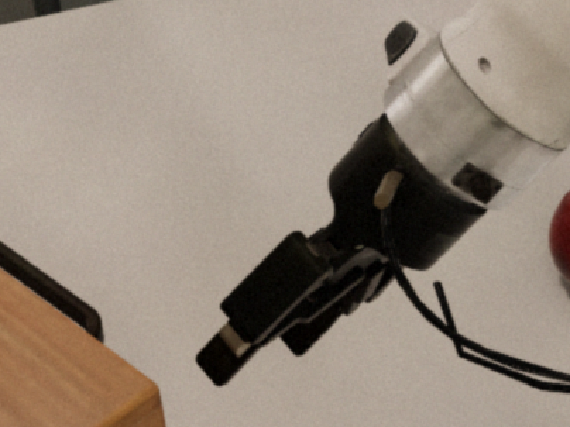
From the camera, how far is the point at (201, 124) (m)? 1.52m
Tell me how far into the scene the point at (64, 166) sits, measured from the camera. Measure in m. 1.49m
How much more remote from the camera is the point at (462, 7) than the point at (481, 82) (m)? 0.74m
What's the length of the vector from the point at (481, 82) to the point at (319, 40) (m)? 0.72m
